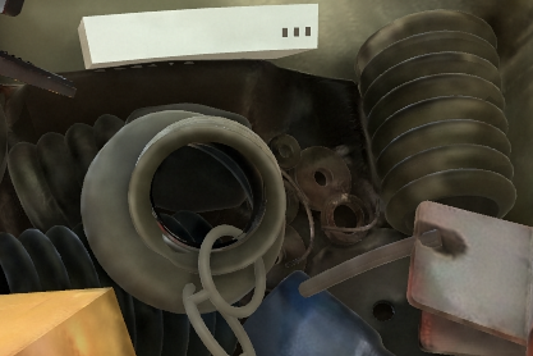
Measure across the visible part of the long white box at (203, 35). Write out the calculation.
Real size ≈ 14.5 cm
Endpoints: (80, 42), (318, 29)
Size in the image = sqrt((318 - 80)^2 + (42 - 29)^2) = 238 px
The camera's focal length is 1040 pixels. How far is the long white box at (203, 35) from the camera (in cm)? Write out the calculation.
Depth = focal length * real size / size in the image = 1040 * 14.5 / 238 = 63.4 cm
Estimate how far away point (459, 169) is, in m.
0.642
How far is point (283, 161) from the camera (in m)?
0.685
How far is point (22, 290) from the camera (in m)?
0.560
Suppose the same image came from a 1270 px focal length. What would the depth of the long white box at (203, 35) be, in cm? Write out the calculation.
Depth = focal length * real size / size in the image = 1270 * 14.5 / 238 = 77.4 cm
